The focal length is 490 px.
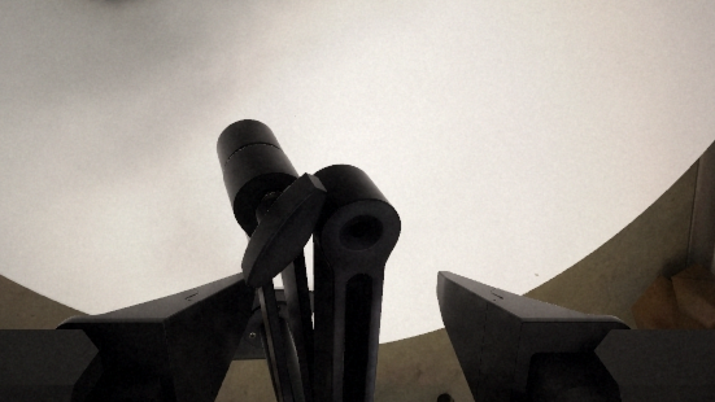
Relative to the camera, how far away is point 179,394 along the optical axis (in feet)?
0.42

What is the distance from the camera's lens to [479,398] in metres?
0.15

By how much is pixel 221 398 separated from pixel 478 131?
52.51 inches

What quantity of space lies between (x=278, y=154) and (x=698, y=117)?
1.833 feet

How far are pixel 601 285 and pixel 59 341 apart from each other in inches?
82.45

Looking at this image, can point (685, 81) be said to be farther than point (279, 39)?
Yes

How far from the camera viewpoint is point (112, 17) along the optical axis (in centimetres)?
30.6

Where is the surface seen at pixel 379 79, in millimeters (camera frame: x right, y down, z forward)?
(18, -97, 391)

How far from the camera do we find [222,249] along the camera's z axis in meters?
0.42

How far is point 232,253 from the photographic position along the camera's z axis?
42.1cm

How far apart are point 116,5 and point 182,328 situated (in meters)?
0.26

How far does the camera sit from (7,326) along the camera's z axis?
44.31 inches

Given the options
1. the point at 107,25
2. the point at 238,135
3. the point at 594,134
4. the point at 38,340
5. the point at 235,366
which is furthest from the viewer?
the point at 235,366

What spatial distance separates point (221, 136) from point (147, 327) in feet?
0.30

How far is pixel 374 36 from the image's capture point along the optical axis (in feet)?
1.22

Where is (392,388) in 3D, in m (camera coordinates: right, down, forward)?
(0.125, 0.672, 1.757)

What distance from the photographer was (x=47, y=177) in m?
0.34

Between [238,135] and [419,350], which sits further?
[419,350]

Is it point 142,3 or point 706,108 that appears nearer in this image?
point 142,3

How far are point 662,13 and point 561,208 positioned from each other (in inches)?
8.22

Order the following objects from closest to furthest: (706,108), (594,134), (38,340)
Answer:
(38,340) → (594,134) → (706,108)

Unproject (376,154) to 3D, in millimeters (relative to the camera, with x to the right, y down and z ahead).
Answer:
(17, -40, 424)

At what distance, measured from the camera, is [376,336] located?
169 mm
